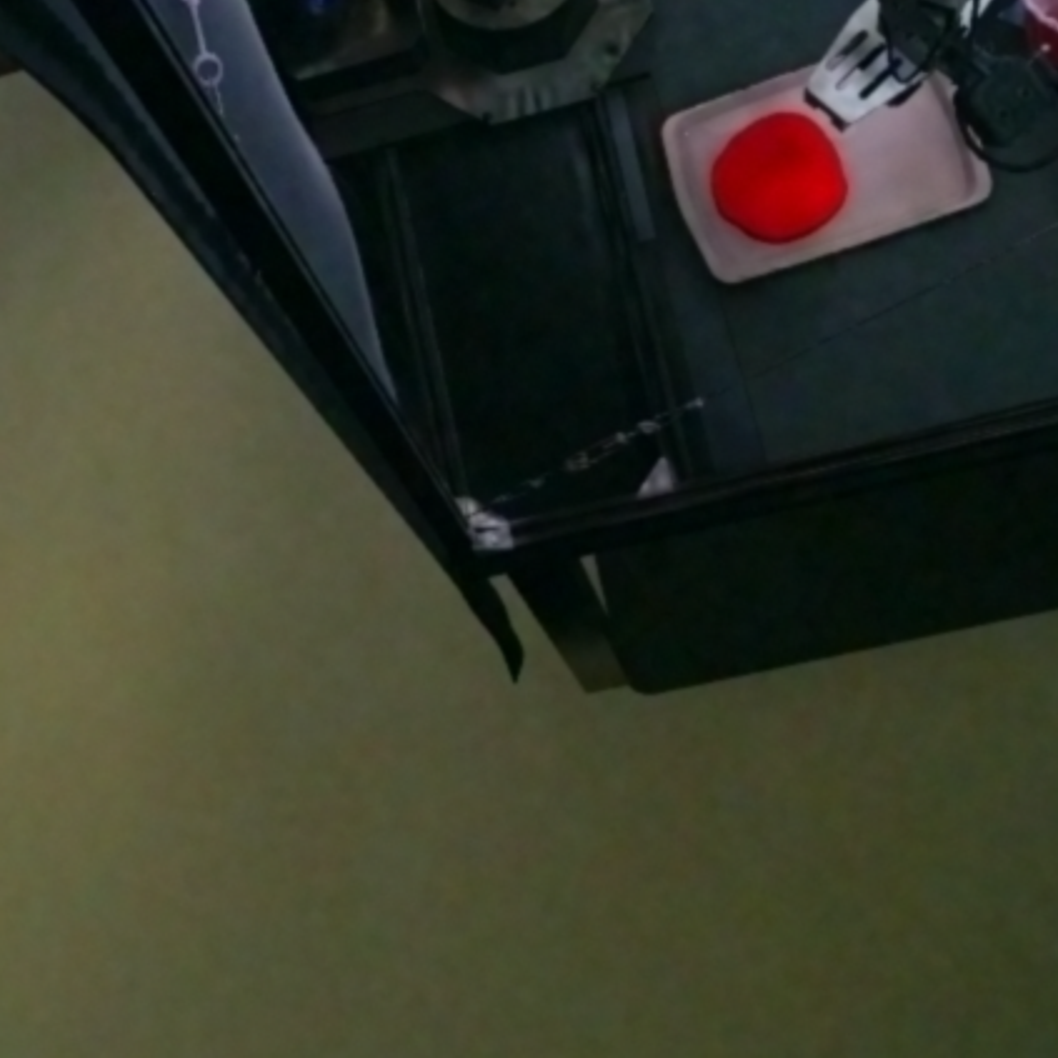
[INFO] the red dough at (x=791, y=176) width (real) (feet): 0.3
